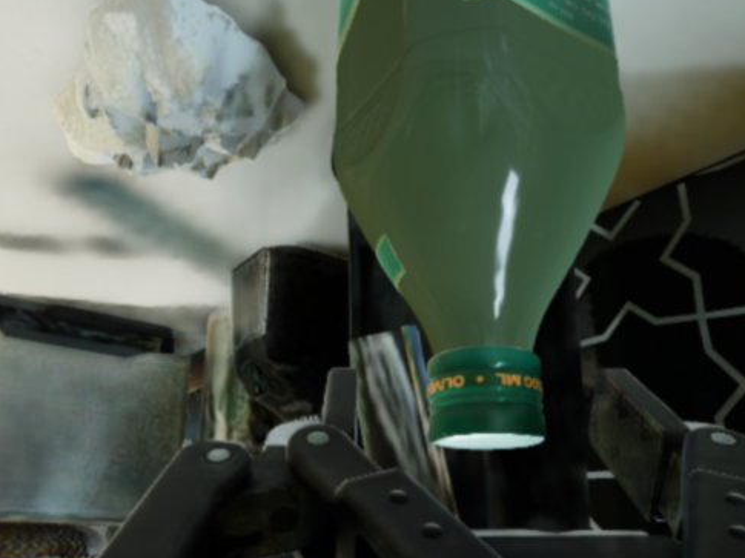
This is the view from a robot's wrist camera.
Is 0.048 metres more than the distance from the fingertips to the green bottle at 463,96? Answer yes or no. No.
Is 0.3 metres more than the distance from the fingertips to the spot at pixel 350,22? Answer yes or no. Yes.
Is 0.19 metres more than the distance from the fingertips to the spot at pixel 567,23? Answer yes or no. Yes.
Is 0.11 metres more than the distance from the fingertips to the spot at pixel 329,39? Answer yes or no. No.
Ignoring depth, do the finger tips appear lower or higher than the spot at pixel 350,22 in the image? Lower.
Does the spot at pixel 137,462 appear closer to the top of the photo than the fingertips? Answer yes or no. No.
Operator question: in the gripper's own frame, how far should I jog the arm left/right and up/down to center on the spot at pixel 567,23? 0.026 metres right, 0.095 metres up.
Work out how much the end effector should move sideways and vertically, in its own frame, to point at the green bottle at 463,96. 0.005 metres left, 0.076 metres up.
